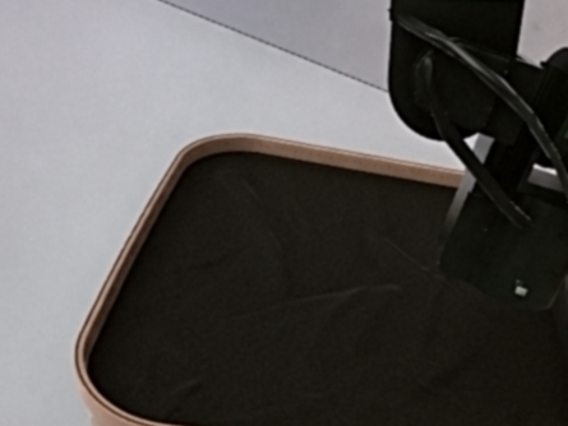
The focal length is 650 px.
How far from the camera would you say the spot at pixel x=38, y=74 is?
Answer: 0.865 m
How far does the camera sit from the pink luggage at pixel x=230, y=356?
Answer: 0.515 m
Who's closer to the camera, the spot at pixel x=312, y=236 or the spot at pixel x=118, y=339?
Answer: The spot at pixel x=118, y=339
Report the depth value at the spot at pixel x=227, y=239.
Answer: 0.640 m
I need to know: is the spot at pixel x=241, y=288 nearer the camera than the spot at pixel x=246, y=214 is?
Answer: Yes
Is distance camera to the spot at pixel x=418, y=255 smaller than 1 m?
Answer: Yes
Compute the norm of the vector from the spot at pixel x=227, y=239 to the pink luggage at pixel x=230, y=356.
Answer: 0.153 m
